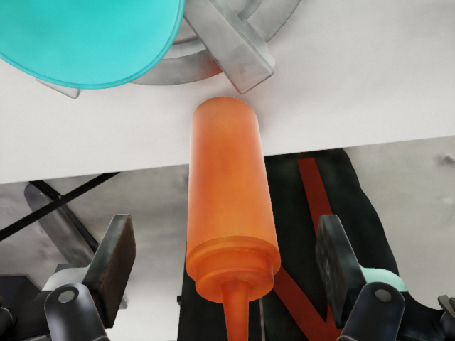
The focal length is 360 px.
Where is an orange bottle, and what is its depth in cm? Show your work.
Location: (220, 175)
Opposite edges: (189, 177), (265, 171)
Span in pixels = √((265 − 189)² + (177 − 171)²) = 76 px
Actual span ≈ 3.3 cm
Depth = focal length × actual span / span in pixels = 360 × 3.3 / 76 = 15.6 cm
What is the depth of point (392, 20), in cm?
15.2
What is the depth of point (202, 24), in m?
0.129
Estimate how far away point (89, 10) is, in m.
0.105
